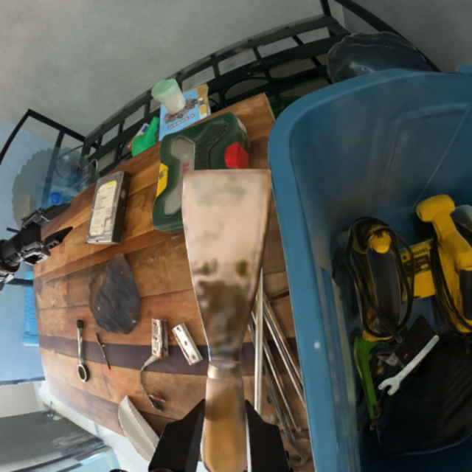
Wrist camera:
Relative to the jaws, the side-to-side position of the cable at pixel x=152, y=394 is 0.140 m to the left.
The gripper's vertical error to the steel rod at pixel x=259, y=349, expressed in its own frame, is 0.038 m down.
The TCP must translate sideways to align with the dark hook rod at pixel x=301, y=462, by 0.096 m to the right.
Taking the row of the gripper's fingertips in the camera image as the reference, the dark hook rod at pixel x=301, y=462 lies below it.
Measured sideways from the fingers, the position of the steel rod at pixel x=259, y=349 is 0.034 m to the right.
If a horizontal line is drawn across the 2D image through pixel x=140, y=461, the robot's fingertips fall above it.
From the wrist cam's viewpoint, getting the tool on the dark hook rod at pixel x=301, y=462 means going down.
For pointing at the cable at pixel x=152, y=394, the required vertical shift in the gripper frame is down.
